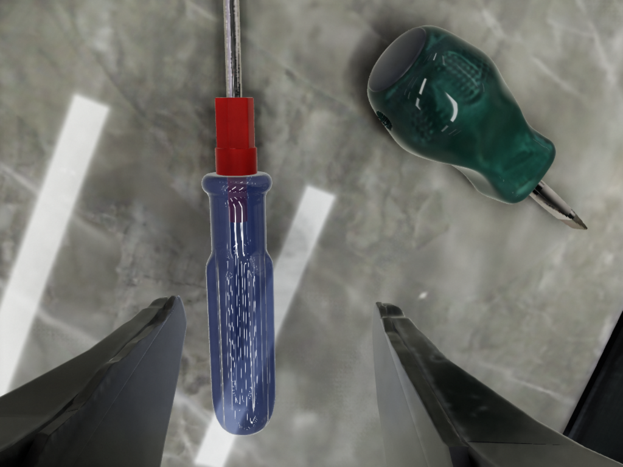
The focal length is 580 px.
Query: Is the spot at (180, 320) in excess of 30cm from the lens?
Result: no
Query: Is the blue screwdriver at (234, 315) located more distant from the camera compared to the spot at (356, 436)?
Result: no
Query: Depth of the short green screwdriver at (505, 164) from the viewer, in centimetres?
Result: ~17.4cm
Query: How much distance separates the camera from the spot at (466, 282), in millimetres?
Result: ~207mm
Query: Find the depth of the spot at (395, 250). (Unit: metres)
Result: ~0.199m
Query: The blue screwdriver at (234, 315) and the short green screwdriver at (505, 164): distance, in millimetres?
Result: ~93mm
